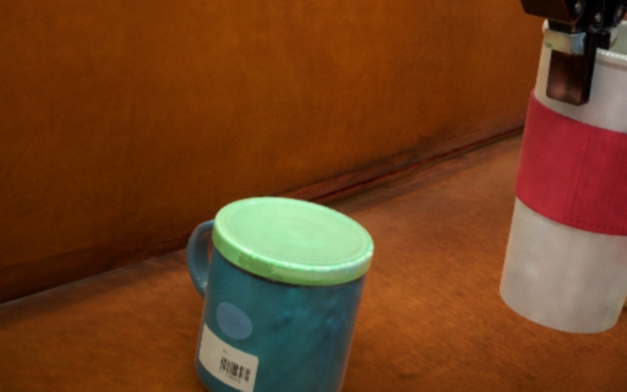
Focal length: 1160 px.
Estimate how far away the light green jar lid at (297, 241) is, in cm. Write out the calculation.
Physical span ≈ 8.3 cm
Endpoints: (213, 228), (373, 254)
Apparent span = √((373 − 213)² + (254 − 228)²) = 162 px
Depth = focal length × physical span ÷ apparent span = 1160 × 8.3 ÷ 162 = 59.4 cm
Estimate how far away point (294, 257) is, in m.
0.576
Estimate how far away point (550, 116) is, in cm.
59.6
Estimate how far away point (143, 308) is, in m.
0.694
